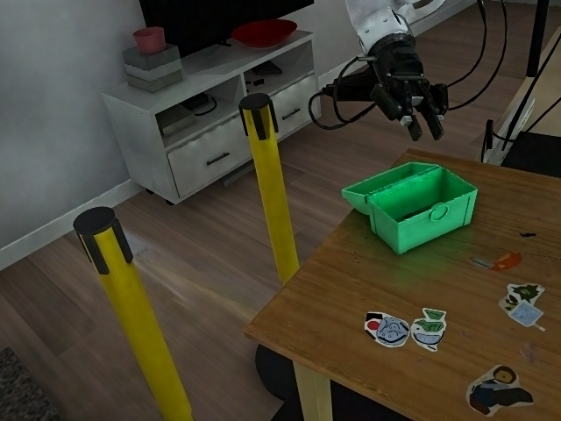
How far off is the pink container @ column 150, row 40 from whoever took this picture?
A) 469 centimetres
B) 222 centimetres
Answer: B
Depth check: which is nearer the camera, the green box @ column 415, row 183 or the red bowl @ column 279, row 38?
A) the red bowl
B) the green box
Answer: B
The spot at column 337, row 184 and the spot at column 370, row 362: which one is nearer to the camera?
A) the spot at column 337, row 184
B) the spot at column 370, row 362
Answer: B
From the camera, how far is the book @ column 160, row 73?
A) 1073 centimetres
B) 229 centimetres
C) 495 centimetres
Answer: B
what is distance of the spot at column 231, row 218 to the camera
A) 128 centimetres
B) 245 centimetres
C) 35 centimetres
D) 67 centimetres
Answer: B
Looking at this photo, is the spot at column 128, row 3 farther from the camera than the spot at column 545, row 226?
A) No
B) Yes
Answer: B
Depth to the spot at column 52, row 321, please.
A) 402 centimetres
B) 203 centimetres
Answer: B
